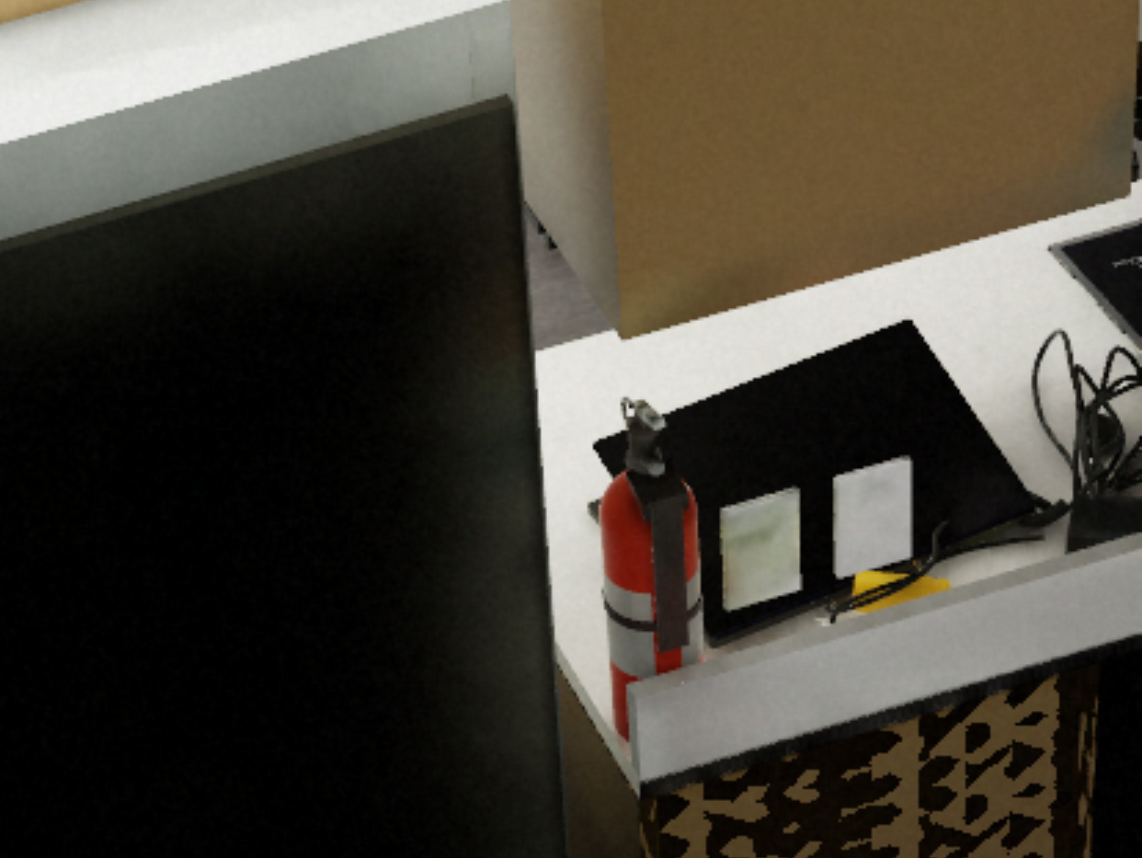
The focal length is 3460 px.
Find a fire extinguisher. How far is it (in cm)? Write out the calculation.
Location: (649, 492)
Opposite edges: (604, 570), (700, 566)
Size in pixels = sqrt((700 - 604)**2 + (570 - 566)**2) = 96 px
True size ~ 8.3 cm
Distance from the camera = focal length * true size / size in pixels = 3460 * 8.3 / 96 = 299.1 cm
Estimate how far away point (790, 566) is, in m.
3.006
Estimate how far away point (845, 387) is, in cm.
335.7
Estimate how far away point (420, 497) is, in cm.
288.5
